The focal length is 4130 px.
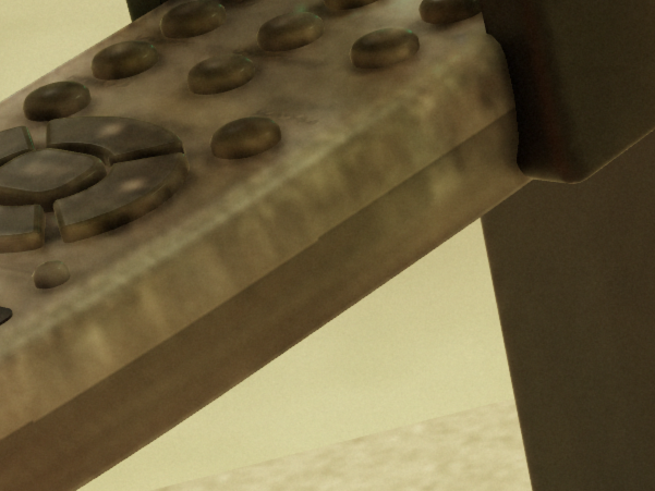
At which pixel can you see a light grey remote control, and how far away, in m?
(244, 95), 0.413 m

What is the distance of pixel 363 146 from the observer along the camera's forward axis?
15.78 inches

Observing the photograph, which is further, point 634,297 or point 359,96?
point 634,297

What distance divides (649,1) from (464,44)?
22mm

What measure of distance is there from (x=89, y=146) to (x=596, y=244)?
0.58 m

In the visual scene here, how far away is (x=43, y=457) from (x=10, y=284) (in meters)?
0.02

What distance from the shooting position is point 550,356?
1.01 m

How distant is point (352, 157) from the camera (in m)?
0.40

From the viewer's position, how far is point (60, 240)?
1.285 feet

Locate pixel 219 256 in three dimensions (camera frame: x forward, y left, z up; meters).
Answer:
(0.389, 0.010, -0.001)

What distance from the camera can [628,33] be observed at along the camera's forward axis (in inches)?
16.55

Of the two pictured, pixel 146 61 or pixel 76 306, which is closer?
pixel 76 306

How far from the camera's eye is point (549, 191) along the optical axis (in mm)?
984

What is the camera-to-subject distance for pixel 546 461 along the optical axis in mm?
1024

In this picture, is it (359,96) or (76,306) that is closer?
(76,306)

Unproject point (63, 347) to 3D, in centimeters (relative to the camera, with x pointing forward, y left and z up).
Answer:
(37.7, 2.4, -0.9)

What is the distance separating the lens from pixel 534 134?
41.6cm
